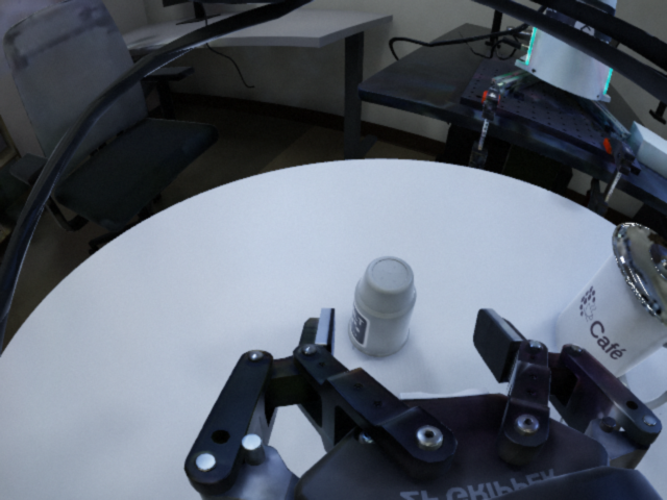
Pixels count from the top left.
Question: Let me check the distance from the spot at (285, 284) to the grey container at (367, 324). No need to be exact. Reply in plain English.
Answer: A string stretched from the spot at (285, 284) to the grey container at (367, 324) would measure 0.09 m.

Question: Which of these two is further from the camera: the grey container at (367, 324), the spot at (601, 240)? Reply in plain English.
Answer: Comparing the grey container at (367, 324) with the spot at (601, 240), the object at greater depth is the spot at (601, 240).

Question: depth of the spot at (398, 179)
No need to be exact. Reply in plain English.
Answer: Seen from the camera, the spot at (398, 179) lies at a depth of 0.36 m.

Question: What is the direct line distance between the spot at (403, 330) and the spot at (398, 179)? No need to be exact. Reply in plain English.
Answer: From the spot at (403, 330) to the spot at (398, 179) it is 0.20 m.

